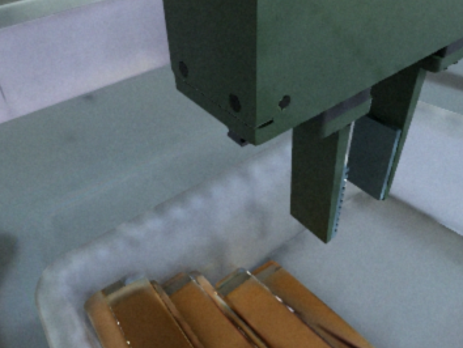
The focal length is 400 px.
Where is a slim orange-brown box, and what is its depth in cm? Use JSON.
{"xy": [277, 315], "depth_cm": 23.3}
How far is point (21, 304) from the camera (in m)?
0.321
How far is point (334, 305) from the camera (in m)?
0.282
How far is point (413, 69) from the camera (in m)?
0.167
